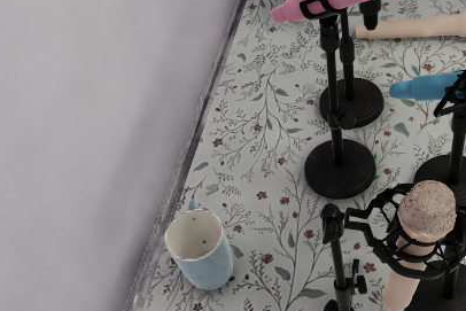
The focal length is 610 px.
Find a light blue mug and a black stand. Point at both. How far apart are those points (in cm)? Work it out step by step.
Light blue mug: pixel (194, 231), depth ≈ 89.6 cm
Black stand: pixel (346, 175), depth ≈ 95.5 cm
Difference across the image ≈ 24.9 cm
Depth difference = 95.5 - 89.6 = 5.9 cm
Distance = sqrt(difference across the image^2 + depth difference^2) = sqrt(24.9^2 + 5.9^2) = 25.6 cm
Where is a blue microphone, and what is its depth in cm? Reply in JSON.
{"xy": [426, 88], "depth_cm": 76.9}
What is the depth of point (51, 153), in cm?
71.9
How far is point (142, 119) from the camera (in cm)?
94.1
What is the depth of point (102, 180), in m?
0.839
